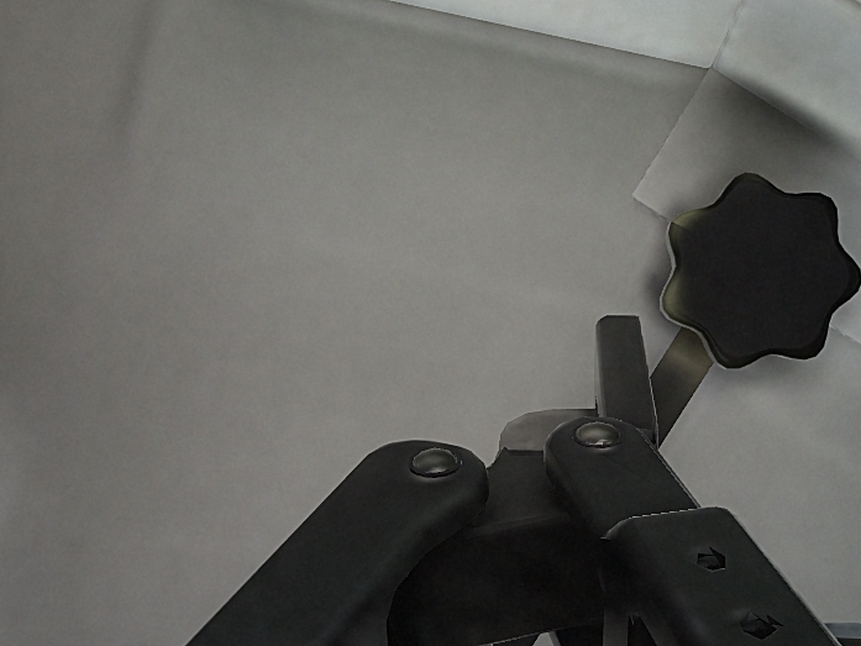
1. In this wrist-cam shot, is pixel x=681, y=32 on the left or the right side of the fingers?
left
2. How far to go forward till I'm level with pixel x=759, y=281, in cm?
1.9 centimeters
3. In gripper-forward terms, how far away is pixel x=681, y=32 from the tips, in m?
0.033 meters
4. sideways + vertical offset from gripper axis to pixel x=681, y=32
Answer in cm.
left: 1.6 centimeters, up: 4.4 centimeters
